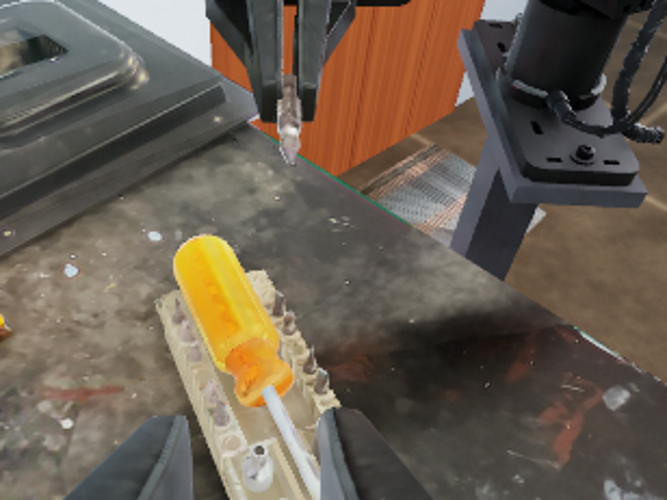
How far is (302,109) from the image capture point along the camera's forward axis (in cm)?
17.2

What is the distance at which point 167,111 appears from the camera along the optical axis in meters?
0.44

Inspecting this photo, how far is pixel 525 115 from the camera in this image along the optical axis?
458 mm

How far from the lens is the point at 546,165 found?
0.42m

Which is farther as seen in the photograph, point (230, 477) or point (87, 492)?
point (230, 477)

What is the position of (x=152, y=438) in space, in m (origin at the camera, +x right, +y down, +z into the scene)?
(-0.021, 0.021, 0.067)

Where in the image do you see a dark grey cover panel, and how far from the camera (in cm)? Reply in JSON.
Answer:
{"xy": [31, 130], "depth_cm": 39.0}

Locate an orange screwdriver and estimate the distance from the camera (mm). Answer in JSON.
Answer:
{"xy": [254, 336], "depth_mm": 260}

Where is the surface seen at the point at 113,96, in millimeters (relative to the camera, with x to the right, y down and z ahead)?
(-147, -96, 429)

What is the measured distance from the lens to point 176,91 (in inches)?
17.37

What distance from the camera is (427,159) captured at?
1.81m

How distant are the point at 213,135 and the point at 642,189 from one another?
27.5 cm

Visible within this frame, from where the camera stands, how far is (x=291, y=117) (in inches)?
6.45

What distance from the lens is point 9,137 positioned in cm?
38.3

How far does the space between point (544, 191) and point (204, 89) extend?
233 millimetres

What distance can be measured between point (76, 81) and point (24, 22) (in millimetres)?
87

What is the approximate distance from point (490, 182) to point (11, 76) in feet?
1.13
